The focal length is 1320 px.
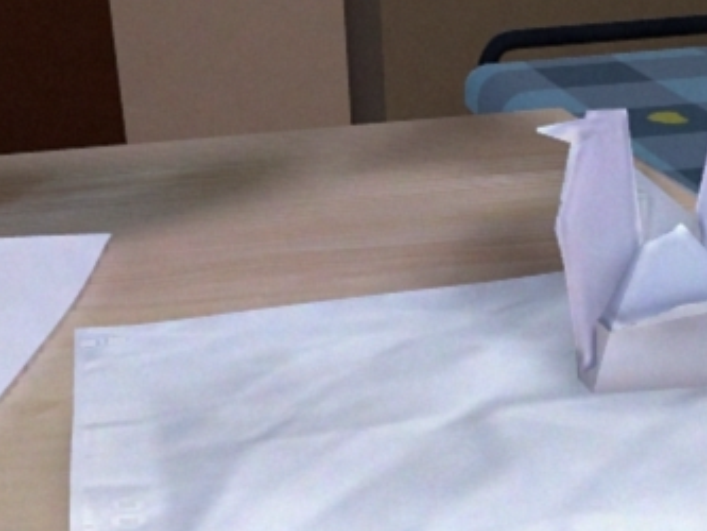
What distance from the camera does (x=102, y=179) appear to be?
666 mm

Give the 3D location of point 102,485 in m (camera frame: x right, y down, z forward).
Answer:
(-0.062, 0.054, 0.322)

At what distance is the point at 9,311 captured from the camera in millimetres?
463

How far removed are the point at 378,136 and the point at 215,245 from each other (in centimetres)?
21.0

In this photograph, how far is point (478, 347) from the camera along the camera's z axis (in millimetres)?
403

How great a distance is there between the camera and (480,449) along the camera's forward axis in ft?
1.092

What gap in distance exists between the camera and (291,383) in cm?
38.4

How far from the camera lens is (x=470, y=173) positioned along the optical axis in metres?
0.631

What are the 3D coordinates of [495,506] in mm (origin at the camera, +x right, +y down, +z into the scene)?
(33, 56, 303)

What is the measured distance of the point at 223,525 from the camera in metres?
0.302

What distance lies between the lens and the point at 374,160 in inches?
26.38

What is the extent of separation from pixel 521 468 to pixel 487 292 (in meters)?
0.137
